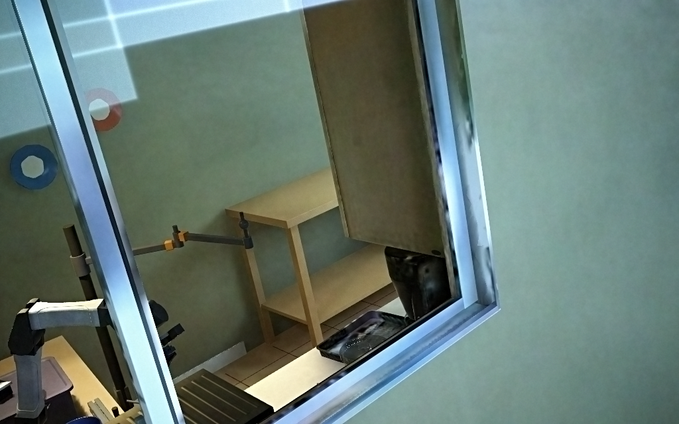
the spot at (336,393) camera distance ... 4.3 feet.
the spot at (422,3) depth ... 4.4 feet.
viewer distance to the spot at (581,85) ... 5.5 feet.
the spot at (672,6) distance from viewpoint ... 6.4 feet.
